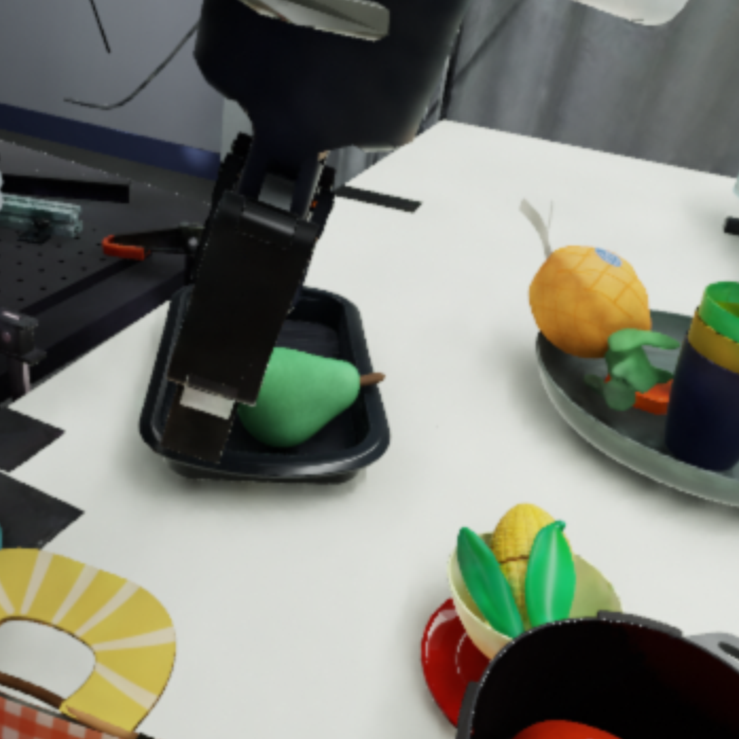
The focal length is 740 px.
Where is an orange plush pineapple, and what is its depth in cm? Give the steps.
Location: (583, 310)
Edges: (521, 203), (648, 389)
Size in the image = √((648 - 521)² + (389 - 203)²) = 225 px
Physical size ≈ 18.0 cm
Distance from the camera = focal length · physical size / size in the image = 740 · 18.0 / 225 = 59.2 cm
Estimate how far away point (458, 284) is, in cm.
75.2
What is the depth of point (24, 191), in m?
0.84
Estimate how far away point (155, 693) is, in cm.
21.8
